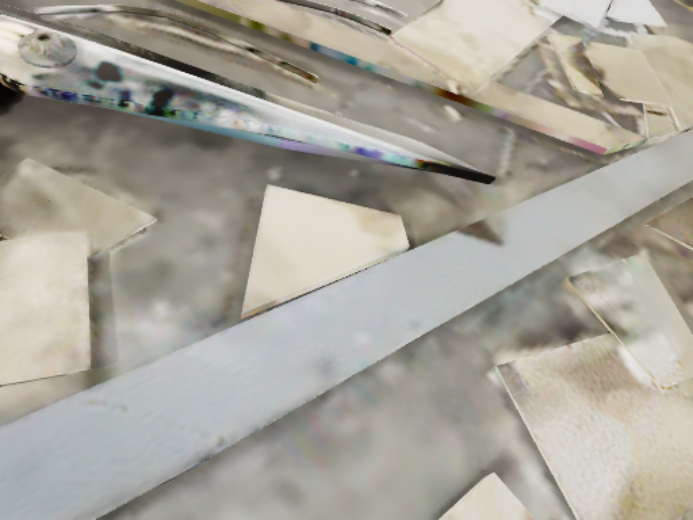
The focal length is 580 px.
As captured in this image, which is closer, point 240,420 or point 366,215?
point 240,420

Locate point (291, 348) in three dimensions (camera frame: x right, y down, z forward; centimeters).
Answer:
(-1.2, 2.0, 12.7)

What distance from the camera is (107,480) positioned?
4.08 inches

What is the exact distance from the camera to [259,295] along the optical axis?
0.443ft

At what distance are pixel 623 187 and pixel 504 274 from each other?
0.066 m

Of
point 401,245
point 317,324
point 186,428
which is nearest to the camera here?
point 186,428

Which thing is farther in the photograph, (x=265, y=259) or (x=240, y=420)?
(x=265, y=259)

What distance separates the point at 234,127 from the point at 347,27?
0.246 feet

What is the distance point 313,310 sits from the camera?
0.441 feet

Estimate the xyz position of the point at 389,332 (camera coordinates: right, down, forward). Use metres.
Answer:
(0.010, 0.017, 0.136)

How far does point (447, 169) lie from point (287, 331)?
69 millimetres

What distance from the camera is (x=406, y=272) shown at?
0.148m

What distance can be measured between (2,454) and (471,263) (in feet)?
0.372

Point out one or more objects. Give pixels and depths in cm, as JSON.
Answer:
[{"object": "flat blue-grey bar", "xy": [213, 396], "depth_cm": 11.7}, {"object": "cream card", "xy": [317, 256], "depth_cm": 14.6}, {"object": "scissors", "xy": [251, 113], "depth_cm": 15.8}, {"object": "long beige strip", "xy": [333, 44], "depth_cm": 19.8}]

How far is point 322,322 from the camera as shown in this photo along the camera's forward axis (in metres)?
0.133

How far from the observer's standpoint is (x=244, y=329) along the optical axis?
12.7cm

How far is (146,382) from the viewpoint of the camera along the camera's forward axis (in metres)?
0.115

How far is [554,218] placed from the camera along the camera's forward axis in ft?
0.569
